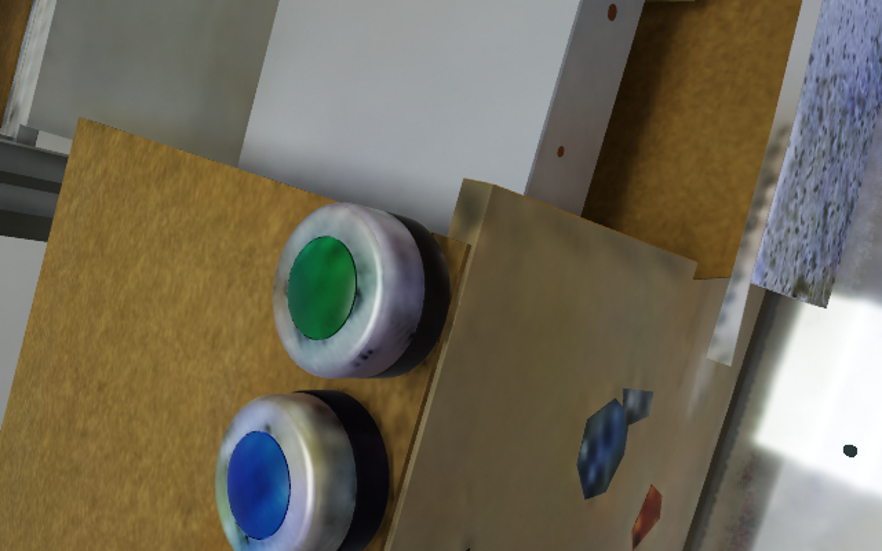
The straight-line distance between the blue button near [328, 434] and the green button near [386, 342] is 2 inches.
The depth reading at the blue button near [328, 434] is 10 inches.
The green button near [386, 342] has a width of 3 inches.
